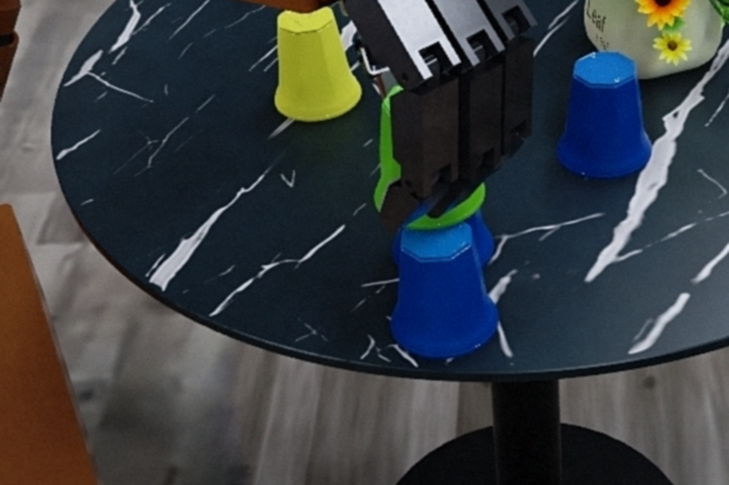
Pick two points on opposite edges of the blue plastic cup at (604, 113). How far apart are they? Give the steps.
Actual size ~ 9.7 cm
Edges: (604, 52), (604, 179)
Size in the image = 179 - 52 = 127 px
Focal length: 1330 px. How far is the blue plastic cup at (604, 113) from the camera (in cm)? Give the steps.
Distance from the camera = focal length * actual size / size in the image = 1330 * 9.7 / 127 = 101.6 cm
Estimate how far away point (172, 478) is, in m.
1.79
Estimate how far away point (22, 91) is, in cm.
254.5
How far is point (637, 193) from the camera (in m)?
1.01
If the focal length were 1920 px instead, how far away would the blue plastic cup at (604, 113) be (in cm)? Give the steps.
Distance from the camera = focal length * actual size / size in the image = 1920 * 9.7 / 127 = 146.6 cm
